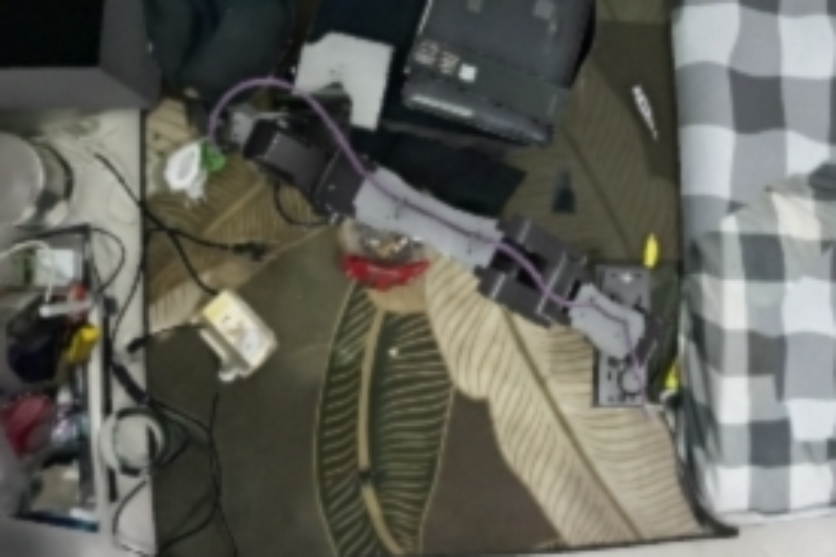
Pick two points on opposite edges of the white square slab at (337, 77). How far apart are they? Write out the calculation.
True span ≈ 12.2 cm
Opposite edges: (298, 69), (383, 87)
Span in pixels = √((383 − 298)² + (87 − 69)²) = 87 px
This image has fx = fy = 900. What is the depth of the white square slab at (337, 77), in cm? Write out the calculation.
Distance from the camera = focal length × true span / span in pixels = 900 × 12.2 / 87 = 126.2 cm
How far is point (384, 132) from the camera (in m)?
1.408
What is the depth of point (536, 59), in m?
1.245
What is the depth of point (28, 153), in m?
1.247
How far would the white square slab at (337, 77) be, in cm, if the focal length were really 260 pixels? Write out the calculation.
Distance from the camera = focal length × true span / span in pixels = 260 × 12.2 / 87 = 36.5 cm
